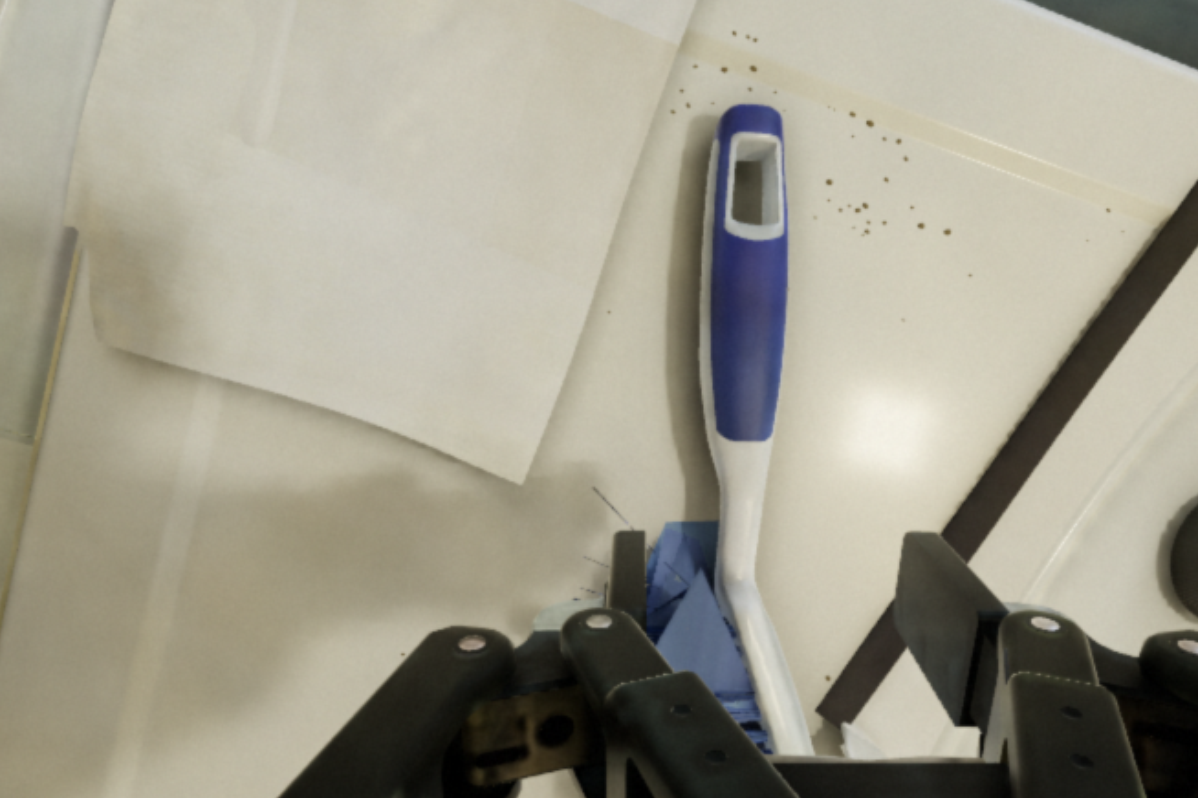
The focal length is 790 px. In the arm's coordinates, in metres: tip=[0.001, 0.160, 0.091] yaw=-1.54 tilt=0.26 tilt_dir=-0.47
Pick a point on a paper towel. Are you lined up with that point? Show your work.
Paper towel: at (425, 70)
Spot straight below the gripper: (683, 502)
Offset right in the picture ≈ -0.081 m
Offset up in the picture ≈ 0.132 m
Picture right, in the arm's axes = (cos(yaw), sin(yaw)) = (cos(-1.54), sin(-1.54)) = (0.031, -1.000)
Picture up, in the arm's axes = (-sin(yaw), cos(yaw)) = (1.000, 0.031)
Move = offset right × picture right + offset up × picture up = -0.081 × (0.031, -1.000) + 0.132 × (1.000, 0.031) = (0.129, 0.085) m
Goal = tip + move = (0.001, 0.160) + (0.129, 0.085) = (0.130, 0.245) m
Length of the move = √(0.129² + 0.085²) = 0.154 m
Lined up (within 0.02 m)? 0.154 ≥ 0.02, so no
